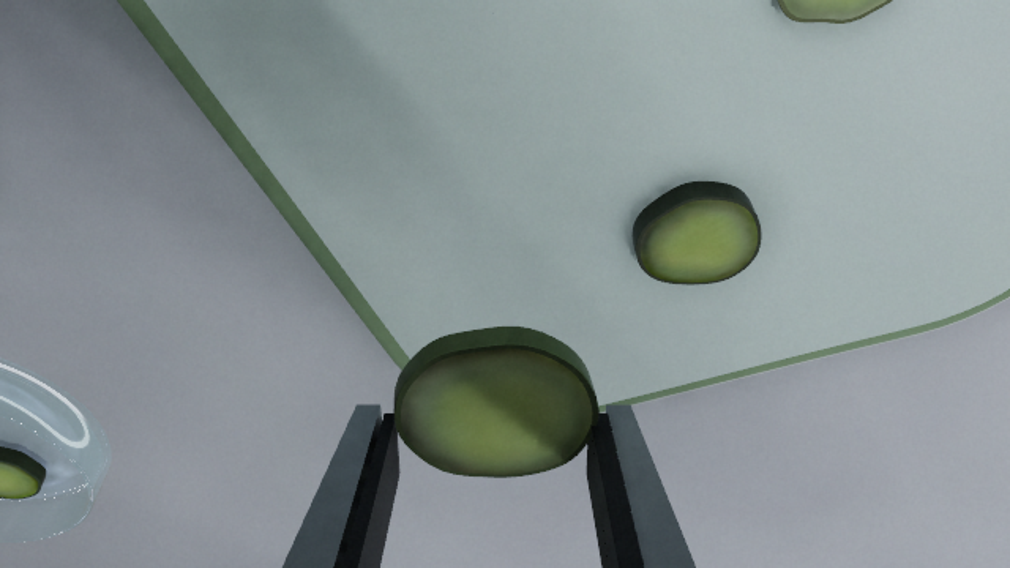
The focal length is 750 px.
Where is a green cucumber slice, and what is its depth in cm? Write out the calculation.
Position in the image: (483, 420)
Endpoints: (394, 402), (598, 402)
Size in pixels = 598 - 394 = 204 px
Real size ≈ 3.2 cm
Depth = focal length · real size / size in pixels = 750 · 3.2 / 204 = 11.8 cm
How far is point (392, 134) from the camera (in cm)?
17.9
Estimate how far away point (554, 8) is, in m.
0.158
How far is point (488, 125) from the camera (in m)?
0.177
